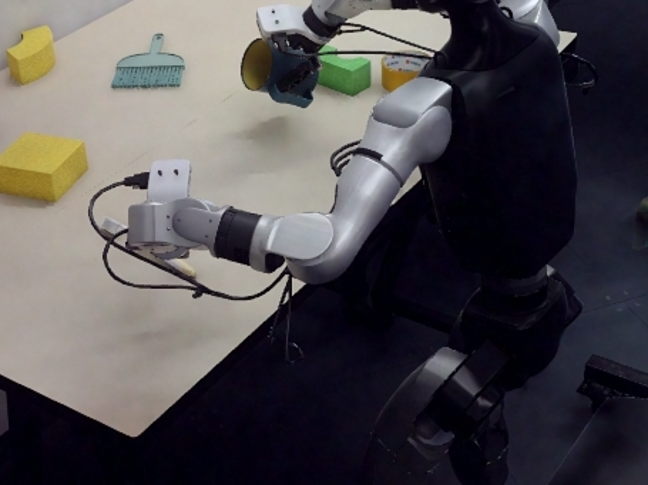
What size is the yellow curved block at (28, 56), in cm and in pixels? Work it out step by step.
Real span ≈ 8.4 cm
Endpoints: (8, 60), (55, 51)
Apparent span = √((55 - 8)² + (60 - 51)²) = 48 px
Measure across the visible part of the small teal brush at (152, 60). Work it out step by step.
Real span ≈ 11.1 cm
Endpoints: (119, 60), (183, 60)
Apparent span = 183 - 119 = 64 px
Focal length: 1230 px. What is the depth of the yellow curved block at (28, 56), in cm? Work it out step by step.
Depth = focal length × real span / apparent span = 1230 × 8.4 / 48 = 215.2 cm
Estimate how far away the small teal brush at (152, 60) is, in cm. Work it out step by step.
Depth = focal length × real span / apparent span = 1230 × 11.1 / 64 = 213.3 cm
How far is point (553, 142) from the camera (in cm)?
152.4
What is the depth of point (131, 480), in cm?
148.1
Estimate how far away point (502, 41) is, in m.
1.439
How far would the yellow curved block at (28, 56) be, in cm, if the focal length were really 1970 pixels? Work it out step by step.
Depth = focal length × real span / apparent span = 1970 × 8.4 / 48 = 344.8 cm
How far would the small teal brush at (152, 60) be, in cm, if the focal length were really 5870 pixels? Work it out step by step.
Depth = focal length × real span / apparent span = 5870 × 11.1 / 64 = 1018.1 cm
